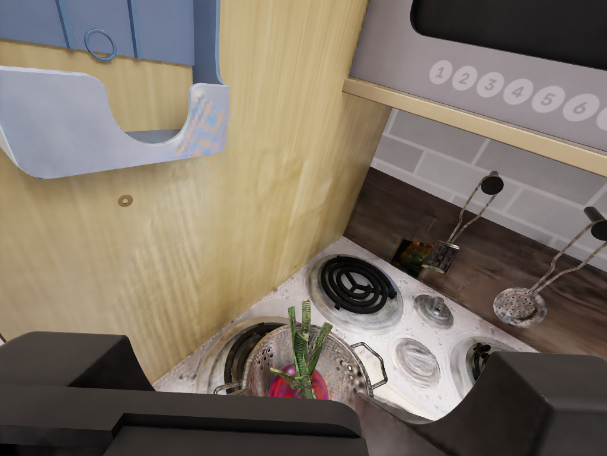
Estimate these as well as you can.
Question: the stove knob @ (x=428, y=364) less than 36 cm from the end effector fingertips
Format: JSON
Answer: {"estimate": true}

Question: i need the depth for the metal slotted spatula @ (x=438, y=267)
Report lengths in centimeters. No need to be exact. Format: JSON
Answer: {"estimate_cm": 32}

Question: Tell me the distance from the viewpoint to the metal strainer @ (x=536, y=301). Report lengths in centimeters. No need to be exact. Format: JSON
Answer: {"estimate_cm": 27}

